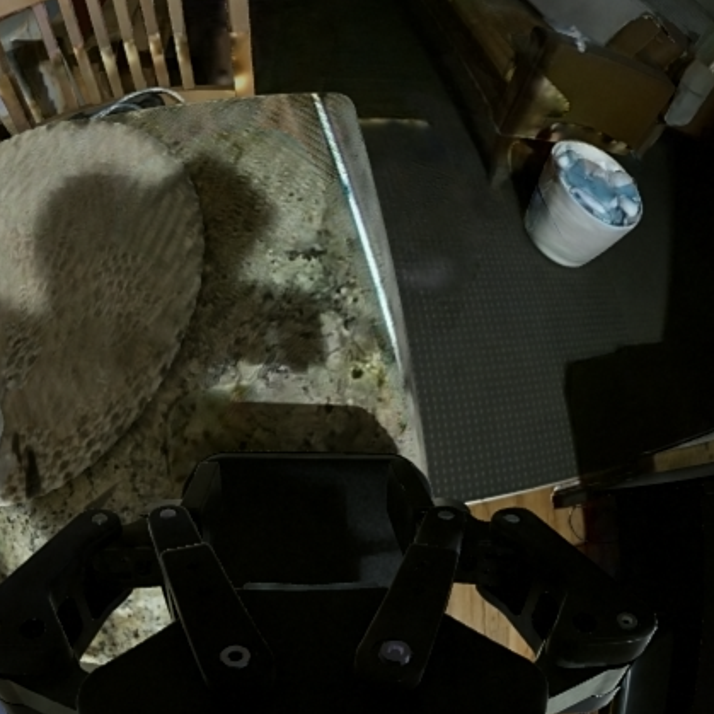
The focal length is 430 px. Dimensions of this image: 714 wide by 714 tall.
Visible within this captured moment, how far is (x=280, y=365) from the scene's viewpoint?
0.909 ft

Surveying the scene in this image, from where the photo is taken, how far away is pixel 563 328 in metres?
1.469

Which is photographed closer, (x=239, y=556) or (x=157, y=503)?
(x=157, y=503)

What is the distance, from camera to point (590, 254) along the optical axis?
56.68 inches

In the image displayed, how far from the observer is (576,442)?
1.338m

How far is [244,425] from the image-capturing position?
0.262 meters

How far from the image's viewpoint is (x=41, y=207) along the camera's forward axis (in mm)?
283

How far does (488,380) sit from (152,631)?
1278 millimetres

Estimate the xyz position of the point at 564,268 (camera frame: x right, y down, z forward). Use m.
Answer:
(0.845, -0.343, 1.560)

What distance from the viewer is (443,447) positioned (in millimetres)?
1268

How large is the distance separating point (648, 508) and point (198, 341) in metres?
1.563

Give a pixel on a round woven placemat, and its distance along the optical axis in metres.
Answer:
(55, 224), 0.280 metres

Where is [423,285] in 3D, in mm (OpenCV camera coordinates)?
(229, -241, 1432)

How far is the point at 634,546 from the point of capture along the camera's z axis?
115.8cm

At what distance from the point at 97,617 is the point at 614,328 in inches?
71.58

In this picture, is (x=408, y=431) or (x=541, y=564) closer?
(x=541, y=564)

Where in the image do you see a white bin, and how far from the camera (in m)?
(576,208), 1.268 m

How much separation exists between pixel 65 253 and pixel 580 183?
1565 mm

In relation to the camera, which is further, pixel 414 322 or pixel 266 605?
pixel 414 322
